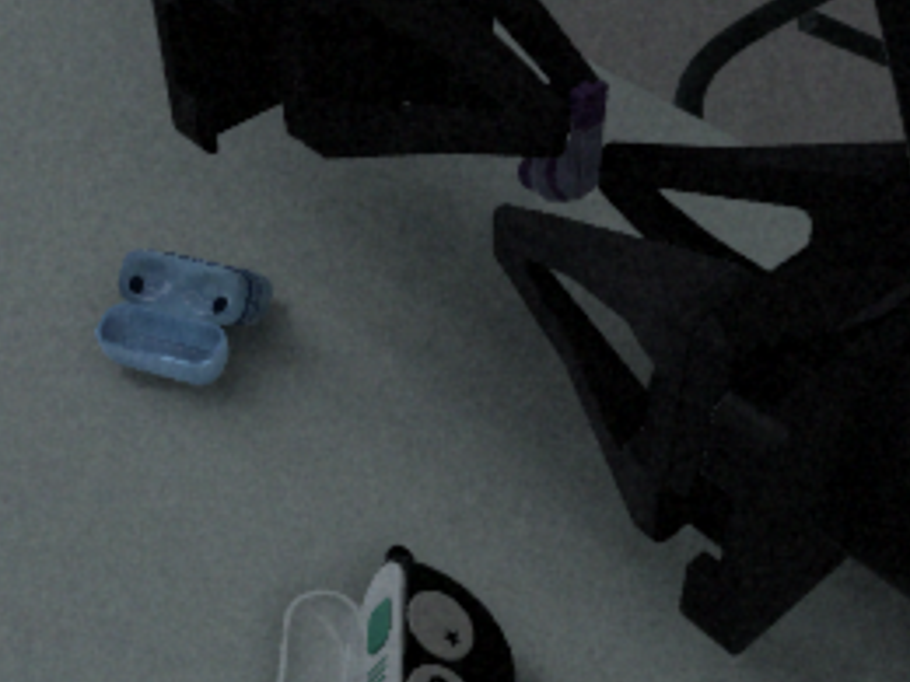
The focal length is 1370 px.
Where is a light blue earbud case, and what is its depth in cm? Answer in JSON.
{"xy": [187, 337], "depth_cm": 48.6}
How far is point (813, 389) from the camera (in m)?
0.239
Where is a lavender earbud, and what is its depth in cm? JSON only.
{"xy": [568, 180], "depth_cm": 33.0}
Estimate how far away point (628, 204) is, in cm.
34.1
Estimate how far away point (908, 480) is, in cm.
24.7
